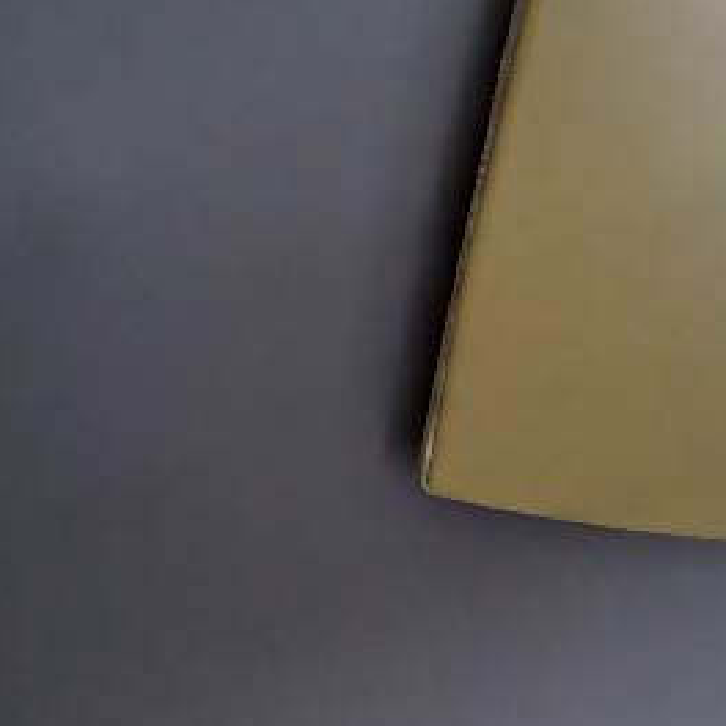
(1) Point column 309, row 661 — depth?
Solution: 11.9 inches.
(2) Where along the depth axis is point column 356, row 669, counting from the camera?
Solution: 12.0 inches.
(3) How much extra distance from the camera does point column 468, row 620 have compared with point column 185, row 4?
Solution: 1.8 inches.
